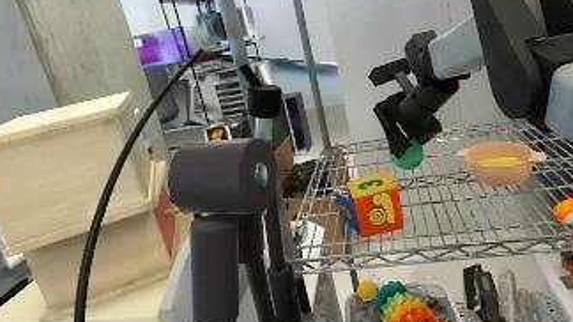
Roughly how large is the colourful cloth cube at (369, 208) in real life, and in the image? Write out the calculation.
Physical span ≈ 10.1 cm
Edge pixels: (362, 177), (376, 235)
Span in pixels = √((376 − 362)² + (235 − 177)²) = 60 px
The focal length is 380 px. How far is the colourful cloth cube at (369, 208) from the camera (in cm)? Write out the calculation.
Depth = focal length × physical span ÷ span in pixels = 380 × 10.1 ÷ 60 = 64.0 cm
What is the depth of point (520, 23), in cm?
30.6
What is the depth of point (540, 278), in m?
1.424
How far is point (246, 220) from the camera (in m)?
0.197
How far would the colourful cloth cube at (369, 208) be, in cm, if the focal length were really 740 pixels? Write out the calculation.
Depth = focal length × physical span ÷ span in pixels = 740 × 10.1 ÷ 60 = 124.6 cm
